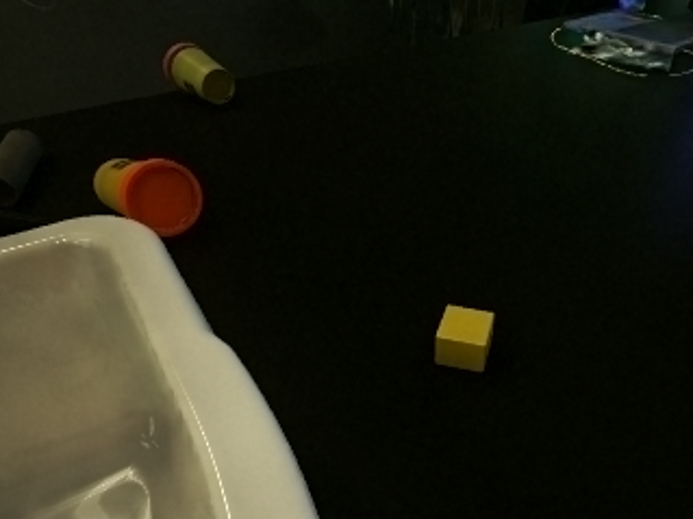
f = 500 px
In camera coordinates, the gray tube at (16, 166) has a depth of 47 cm.
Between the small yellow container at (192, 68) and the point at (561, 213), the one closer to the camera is the point at (561, 213).
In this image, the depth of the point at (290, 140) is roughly 54 cm.
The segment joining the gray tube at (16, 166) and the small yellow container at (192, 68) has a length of 21 cm.
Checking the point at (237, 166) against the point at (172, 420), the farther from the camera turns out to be the point at (237, 166).
